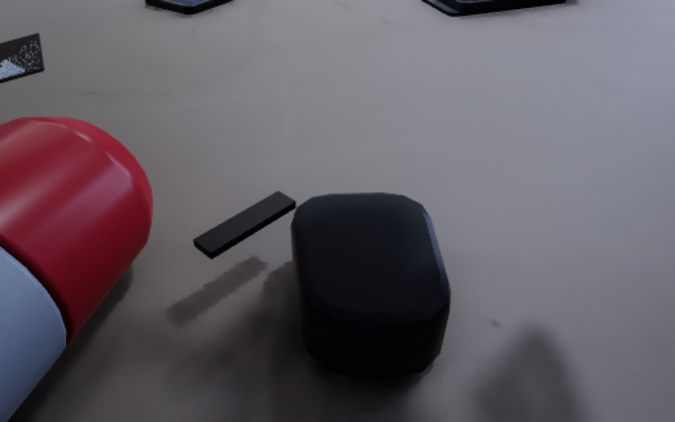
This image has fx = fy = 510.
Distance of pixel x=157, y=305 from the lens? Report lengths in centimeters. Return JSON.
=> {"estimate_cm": 22.4}
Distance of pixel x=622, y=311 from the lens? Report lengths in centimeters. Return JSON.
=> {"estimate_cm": 22.4}
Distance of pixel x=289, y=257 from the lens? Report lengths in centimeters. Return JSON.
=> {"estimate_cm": 24.9}
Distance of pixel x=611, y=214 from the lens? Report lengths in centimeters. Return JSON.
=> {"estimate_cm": 27.8}
